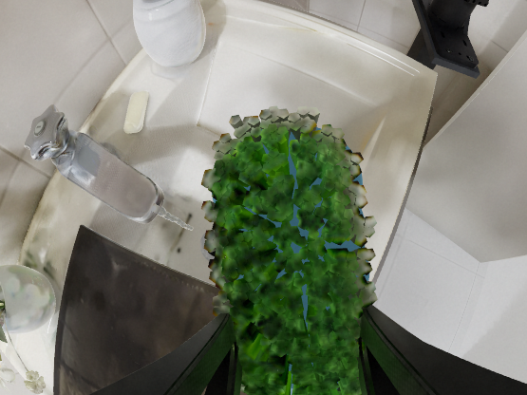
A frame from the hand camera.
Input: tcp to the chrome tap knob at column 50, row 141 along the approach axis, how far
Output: ~0.078 metres.
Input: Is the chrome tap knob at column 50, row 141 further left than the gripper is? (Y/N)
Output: Y.
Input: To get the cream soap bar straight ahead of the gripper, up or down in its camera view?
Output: Up.
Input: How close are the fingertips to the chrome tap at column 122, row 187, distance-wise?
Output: ~0.157 metres.
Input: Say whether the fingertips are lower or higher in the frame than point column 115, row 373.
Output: Higher.
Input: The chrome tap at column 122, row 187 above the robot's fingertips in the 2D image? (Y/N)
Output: Y.
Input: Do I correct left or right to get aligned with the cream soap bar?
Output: Left.
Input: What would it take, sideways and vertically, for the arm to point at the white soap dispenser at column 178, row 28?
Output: 0.106 metres to the left / 0.159 metres up.
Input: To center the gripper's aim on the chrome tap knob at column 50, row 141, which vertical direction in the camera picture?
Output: Up.
